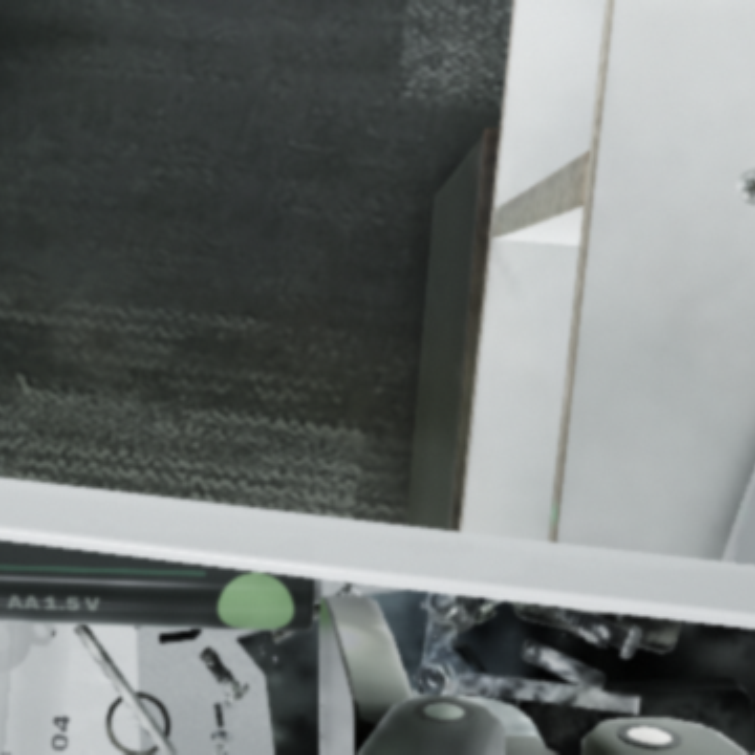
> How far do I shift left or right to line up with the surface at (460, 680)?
right: 4.8 centimeters
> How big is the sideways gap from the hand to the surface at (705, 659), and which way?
right: 8.5 centimeters
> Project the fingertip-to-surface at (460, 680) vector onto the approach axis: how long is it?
1.4 centimeters
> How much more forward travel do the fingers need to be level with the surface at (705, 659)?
2.1 centimeters
